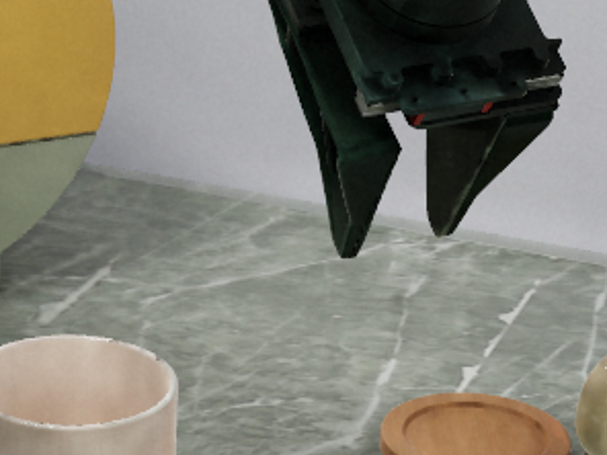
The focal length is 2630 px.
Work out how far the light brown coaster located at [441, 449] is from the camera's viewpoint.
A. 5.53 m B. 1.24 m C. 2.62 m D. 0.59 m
B.
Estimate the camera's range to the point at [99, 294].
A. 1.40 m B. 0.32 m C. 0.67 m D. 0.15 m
A.
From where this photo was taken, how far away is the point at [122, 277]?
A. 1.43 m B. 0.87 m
A.
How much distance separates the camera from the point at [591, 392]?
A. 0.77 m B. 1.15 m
B.
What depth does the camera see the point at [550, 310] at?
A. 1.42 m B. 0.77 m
A.
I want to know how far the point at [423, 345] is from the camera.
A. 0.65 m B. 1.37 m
B.
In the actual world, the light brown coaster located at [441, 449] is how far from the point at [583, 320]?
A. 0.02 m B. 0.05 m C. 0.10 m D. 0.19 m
D.
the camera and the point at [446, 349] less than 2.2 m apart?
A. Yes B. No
A.
